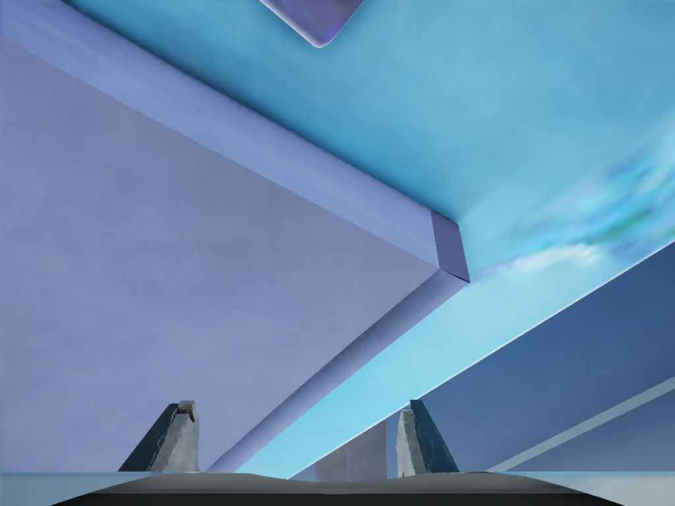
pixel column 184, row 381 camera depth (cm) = 19.4
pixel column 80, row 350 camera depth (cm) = 18.7
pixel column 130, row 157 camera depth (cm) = 13.8
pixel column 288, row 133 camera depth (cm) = 16.3
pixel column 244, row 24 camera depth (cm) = 14.7
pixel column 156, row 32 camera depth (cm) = 15.0
